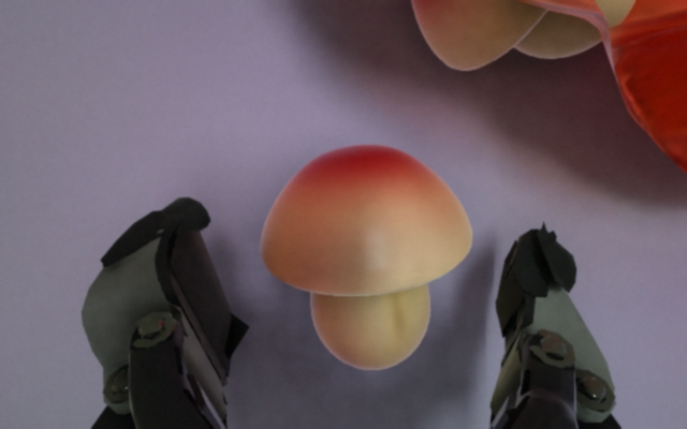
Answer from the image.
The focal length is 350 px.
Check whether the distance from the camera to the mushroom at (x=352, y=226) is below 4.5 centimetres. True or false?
False
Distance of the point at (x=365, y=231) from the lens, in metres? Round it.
Approximately 0.09 metres
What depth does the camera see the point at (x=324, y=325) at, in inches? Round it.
Approximately 4 inches
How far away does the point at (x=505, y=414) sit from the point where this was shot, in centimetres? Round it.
Approximately 7 centimetres
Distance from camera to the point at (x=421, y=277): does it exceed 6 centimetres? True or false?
True
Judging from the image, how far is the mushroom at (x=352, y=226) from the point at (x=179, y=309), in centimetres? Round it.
Approximately 5 centimetres
